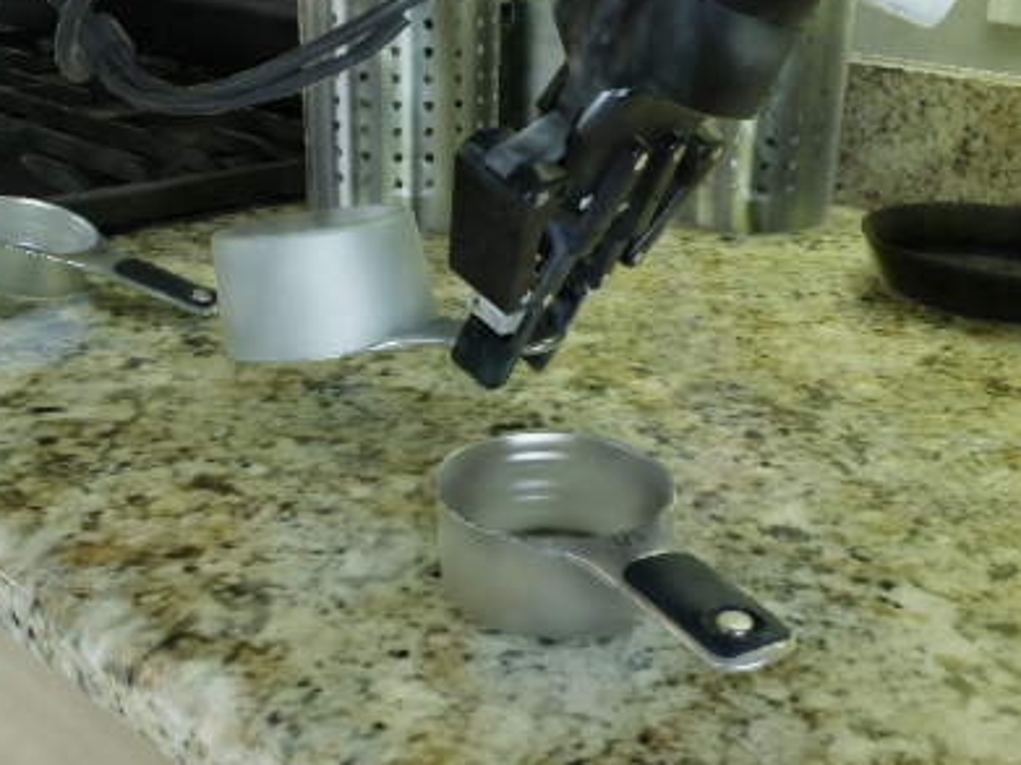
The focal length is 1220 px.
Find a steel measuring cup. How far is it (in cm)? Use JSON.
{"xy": [513, 546], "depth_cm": 33.4}
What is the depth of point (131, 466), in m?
0.433
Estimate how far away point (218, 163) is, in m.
0.762
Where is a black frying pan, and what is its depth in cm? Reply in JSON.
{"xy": [959, 272], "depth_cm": 62.2}
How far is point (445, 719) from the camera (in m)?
0.313
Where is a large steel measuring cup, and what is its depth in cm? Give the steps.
Location: (335, 298)
Edges: (217, 293), (430, 274)
Apparent size = sqrt((430 - 217)**2 + (293 - 274)**2) = 214 px
Physical size ~ 8.0 cm
Depth = focal length * physical size / apparent size = 1220 * 8.0 / 214 = 45.6 cm
